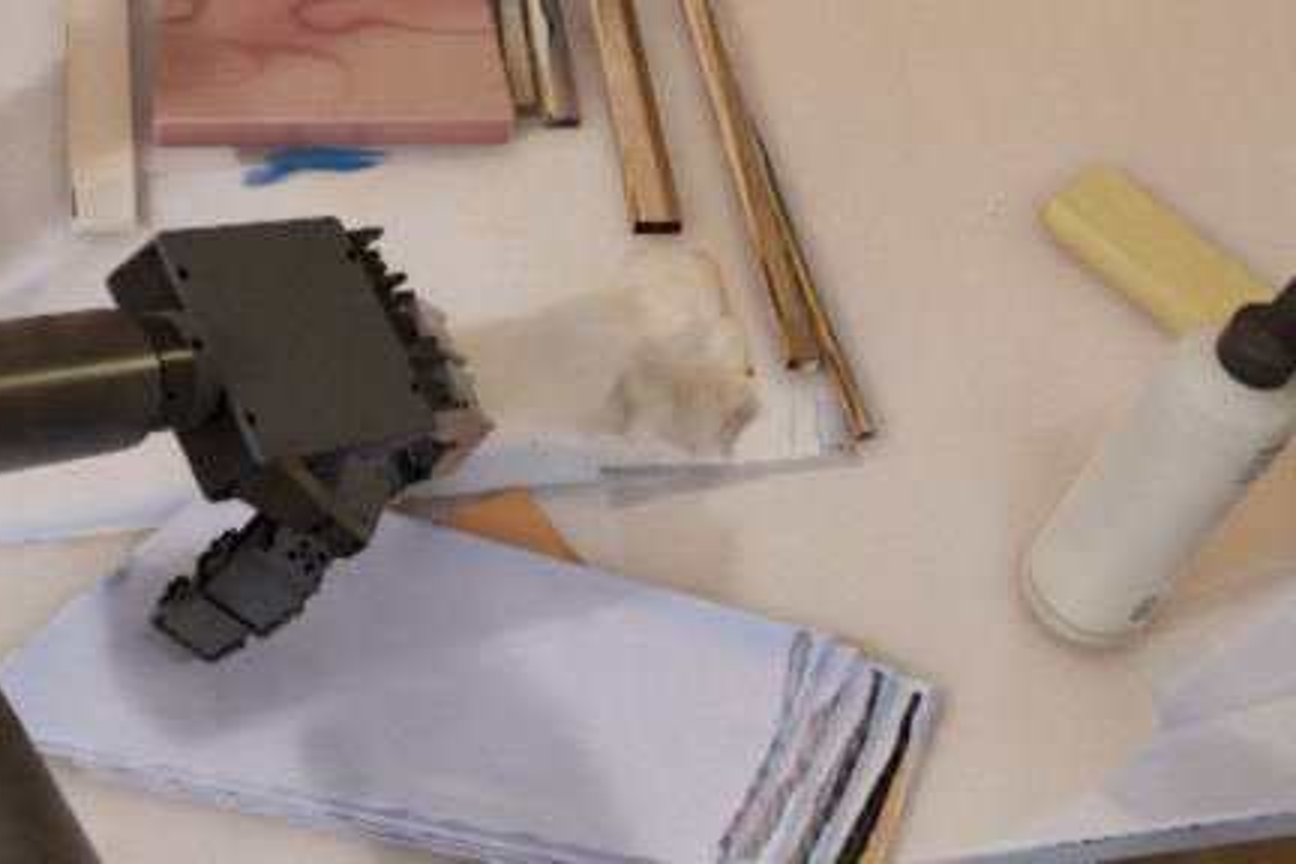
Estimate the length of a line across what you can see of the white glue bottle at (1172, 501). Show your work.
Actual size ≈ 6.0 cm
Edge pixels: (1099, 447), (1215, 533)
Size in the image = √((1215 - 1099)² + (533 - 447)²) = 144 px
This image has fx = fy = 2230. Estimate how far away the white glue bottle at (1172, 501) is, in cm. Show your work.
Distance = focal length × actual size / size in the image = 2230 × 6.0 / 144 = 92.9 cm
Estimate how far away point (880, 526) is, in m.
1.048
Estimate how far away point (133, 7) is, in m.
1.144
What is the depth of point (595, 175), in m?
1.112
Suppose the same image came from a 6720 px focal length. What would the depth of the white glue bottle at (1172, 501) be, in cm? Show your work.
Distance = focal length × actual size / size in the image = 6720 × 6.0 / 144 = 280.0 cm
